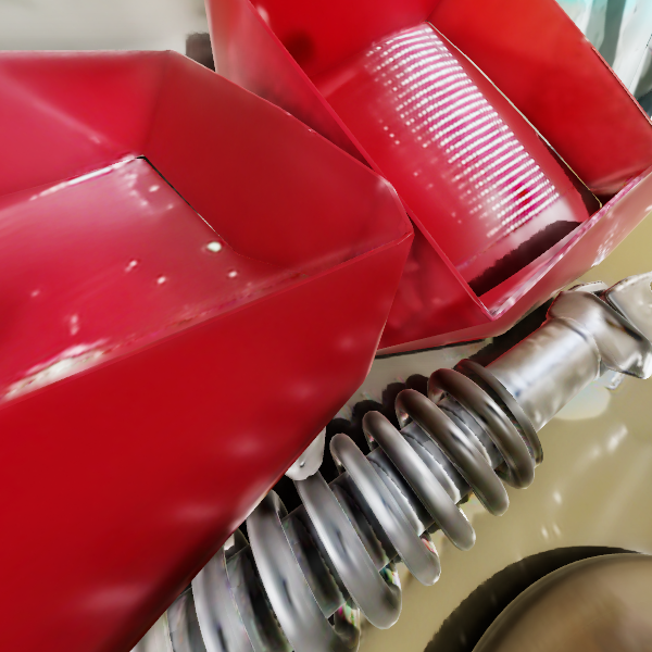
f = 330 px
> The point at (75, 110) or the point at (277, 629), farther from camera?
the point at (75, 110)
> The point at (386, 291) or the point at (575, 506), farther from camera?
the point at (575, 506)
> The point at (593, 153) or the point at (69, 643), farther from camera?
the point at (593, 153)
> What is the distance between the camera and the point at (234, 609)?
100 mm
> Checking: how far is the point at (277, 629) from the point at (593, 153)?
238 mm
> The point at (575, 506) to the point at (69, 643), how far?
145 mm
